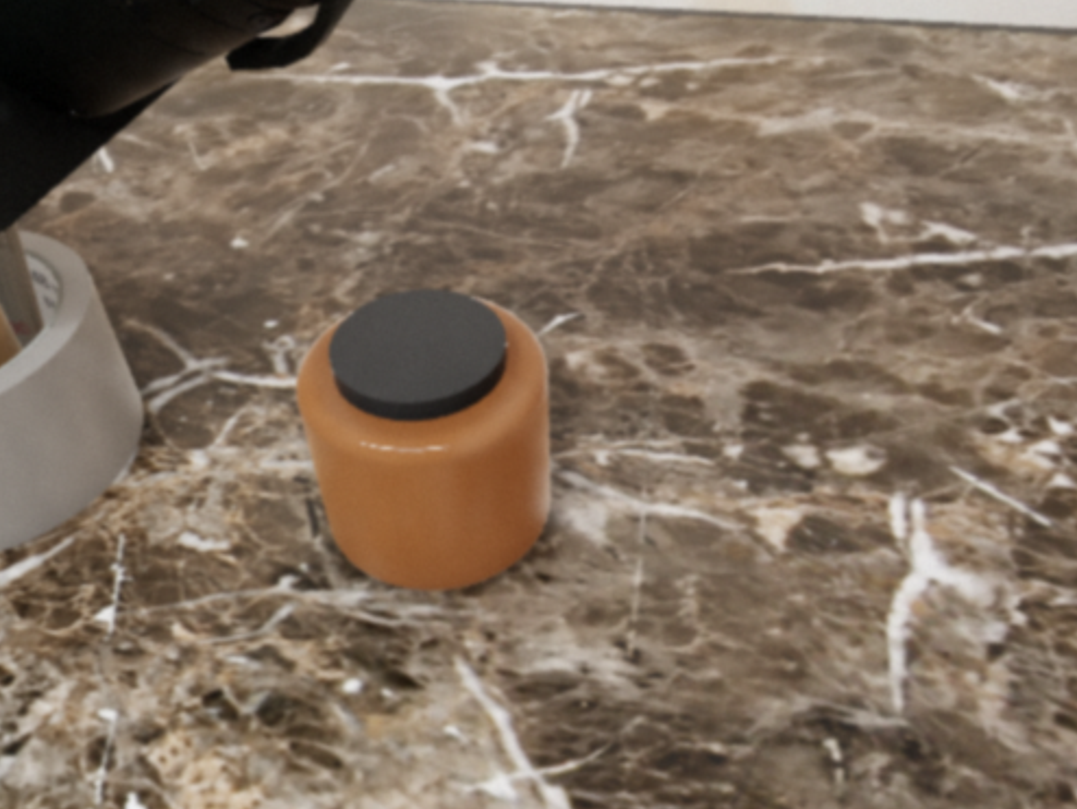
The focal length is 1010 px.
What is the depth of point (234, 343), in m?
0.353
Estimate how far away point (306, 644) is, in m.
0.263
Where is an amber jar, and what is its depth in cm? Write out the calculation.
Location: (417, 496)
Edges: (312, 462), (549, 434)
Size in pixels = sqrt((549 - 312)^2 + (462 - 434)^2) = 239 px
Actual size: about 6.0 cm
Depth = focal length * actual size / size in pixels = 1010 * 6.0 / 239 = 25.4 cm
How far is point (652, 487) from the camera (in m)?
0.294
